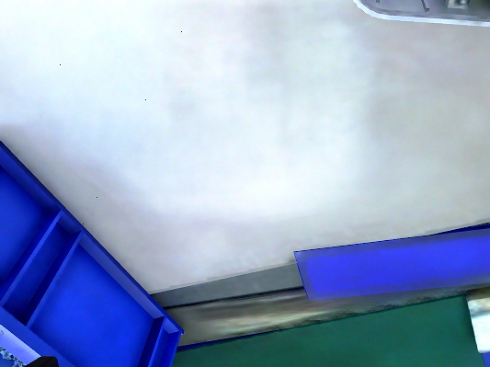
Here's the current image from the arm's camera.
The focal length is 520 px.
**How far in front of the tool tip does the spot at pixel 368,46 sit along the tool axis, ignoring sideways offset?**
0.127 metres.

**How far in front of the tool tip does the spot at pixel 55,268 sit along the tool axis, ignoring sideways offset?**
0.134 metres.

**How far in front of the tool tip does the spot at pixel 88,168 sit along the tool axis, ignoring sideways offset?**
0.152 metres.

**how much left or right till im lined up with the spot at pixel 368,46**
0.028 metres to the right.

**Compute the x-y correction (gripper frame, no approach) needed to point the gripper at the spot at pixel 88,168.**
0.102 metres to the left / 0.018 metres down.

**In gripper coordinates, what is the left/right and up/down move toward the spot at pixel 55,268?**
0.119 metres to the left / 0.064 metres down.

